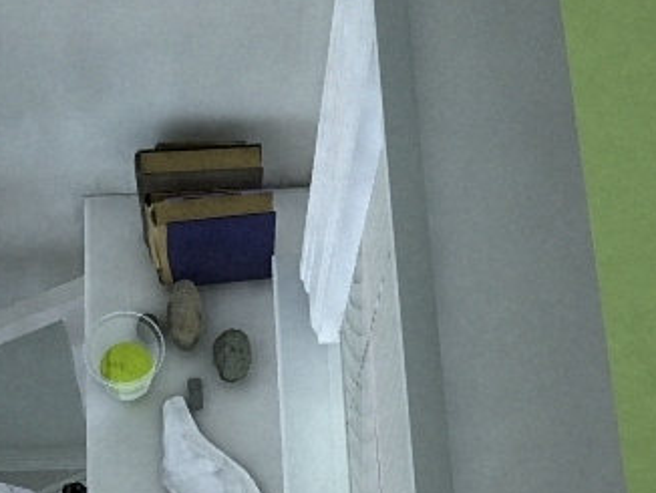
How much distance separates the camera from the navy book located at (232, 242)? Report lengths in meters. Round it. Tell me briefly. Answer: It's about 2.0 m away.
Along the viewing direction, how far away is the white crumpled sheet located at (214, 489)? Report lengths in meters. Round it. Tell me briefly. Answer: Maybe 2.0 m.
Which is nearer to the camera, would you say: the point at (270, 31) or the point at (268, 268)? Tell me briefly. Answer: Pretty sure it's the point at (270, 31).
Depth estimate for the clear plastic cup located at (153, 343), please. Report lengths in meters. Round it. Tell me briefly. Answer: 2.0 m from the camera.
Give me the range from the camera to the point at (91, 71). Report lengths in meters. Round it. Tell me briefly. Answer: The depth is 1.9 m.
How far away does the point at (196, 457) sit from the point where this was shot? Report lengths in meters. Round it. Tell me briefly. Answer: About 2.0 m from the camera.
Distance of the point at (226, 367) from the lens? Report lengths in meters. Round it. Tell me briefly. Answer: The point at (226, 367) sits about 2.1 m away.
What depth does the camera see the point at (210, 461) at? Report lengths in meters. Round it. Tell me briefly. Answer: It's about 2.0 m away.
